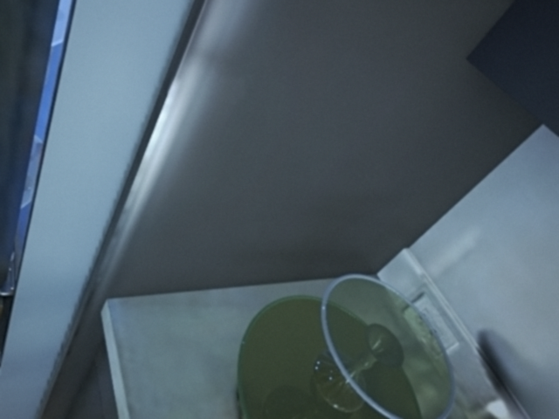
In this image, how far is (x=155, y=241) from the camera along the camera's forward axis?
21.34 inches

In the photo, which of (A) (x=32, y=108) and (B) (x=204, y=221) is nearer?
(A) (x=32, y=108)

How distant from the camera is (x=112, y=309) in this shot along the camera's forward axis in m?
0.591

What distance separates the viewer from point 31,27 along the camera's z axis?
13.21 inches

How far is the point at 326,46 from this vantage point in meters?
0.410

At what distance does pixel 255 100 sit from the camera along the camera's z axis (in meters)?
0.427

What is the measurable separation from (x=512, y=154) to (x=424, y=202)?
19.1cm

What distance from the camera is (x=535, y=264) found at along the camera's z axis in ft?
2.414

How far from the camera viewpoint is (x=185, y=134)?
424 millimetres

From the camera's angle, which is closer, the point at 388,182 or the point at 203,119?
the point at 203,119

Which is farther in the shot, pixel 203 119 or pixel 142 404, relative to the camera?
pixel 142 404

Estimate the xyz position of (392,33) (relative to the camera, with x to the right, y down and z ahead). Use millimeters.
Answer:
(122, -189, 432)

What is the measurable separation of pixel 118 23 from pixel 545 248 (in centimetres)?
76.0

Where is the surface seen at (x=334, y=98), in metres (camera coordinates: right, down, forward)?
(0.065, -0.131, 0.472)

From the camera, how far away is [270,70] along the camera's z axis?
40.5 cm

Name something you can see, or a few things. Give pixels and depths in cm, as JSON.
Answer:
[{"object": "glass cake stand", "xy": [370, 350], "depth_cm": 47.2}]

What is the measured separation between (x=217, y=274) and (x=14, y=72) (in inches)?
16.52

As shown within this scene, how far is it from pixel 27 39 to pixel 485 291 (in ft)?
2.744
